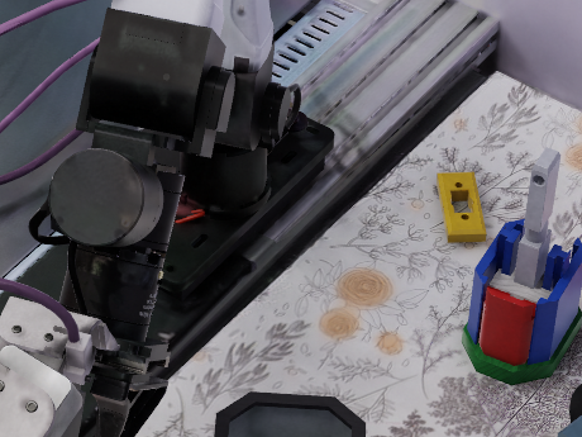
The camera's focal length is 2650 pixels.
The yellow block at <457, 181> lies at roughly 1.96m from the camera.
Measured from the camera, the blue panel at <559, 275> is 1.80m away.
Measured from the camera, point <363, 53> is 2.07m away.
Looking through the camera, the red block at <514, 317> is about 1.79m away.
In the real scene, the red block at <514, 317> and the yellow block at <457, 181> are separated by 0.19m, point to point.
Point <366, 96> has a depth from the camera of 2.04m.
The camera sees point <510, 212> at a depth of 1.95m.
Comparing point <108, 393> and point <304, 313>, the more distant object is point <304, 313>.
